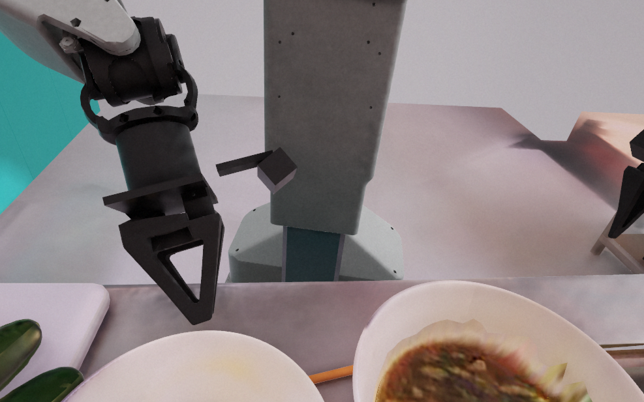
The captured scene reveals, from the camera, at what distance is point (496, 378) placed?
286mm

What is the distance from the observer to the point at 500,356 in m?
0.30

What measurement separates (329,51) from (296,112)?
102 millimetres

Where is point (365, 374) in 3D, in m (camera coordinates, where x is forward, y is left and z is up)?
(0.250, -0.029, -0.115)

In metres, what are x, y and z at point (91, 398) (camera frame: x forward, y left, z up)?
(0.249, 0.152, -0.130)

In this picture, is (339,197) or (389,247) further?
(389,247)

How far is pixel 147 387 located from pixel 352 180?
0.43 m

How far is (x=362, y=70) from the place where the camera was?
0.52 meters

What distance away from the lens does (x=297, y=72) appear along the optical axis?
1.748ft

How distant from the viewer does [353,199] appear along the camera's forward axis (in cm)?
64.8

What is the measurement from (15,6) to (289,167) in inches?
8.87

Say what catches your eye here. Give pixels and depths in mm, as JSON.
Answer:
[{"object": "brown chopstick", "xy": [335, 372], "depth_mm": 312}]

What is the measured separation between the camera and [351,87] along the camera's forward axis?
21.13 inches

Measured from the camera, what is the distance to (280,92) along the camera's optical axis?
0.55 metres

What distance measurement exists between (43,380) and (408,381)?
0.814ft

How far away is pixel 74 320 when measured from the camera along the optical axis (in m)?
0.32

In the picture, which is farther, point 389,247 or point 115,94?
point 389,247

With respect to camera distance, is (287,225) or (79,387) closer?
(79,387)
